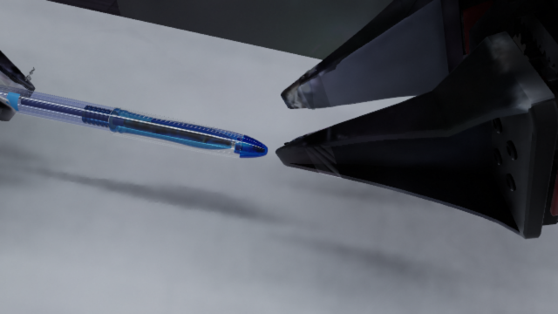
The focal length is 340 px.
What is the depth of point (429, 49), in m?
0.136
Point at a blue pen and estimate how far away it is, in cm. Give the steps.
Pixel: (22, 100)
Edges: (6, 98), (107, 118)
Apparent size = sqrt((107 - 6)^2 + (118 - 98)^2) = 103 px
Real size ≈ 4.1 cm
Distance = focal length * real size / apparent size = 340 * 4.1 / 103 = 13.5 cm
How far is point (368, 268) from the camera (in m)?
0.183
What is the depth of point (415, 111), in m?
0.101
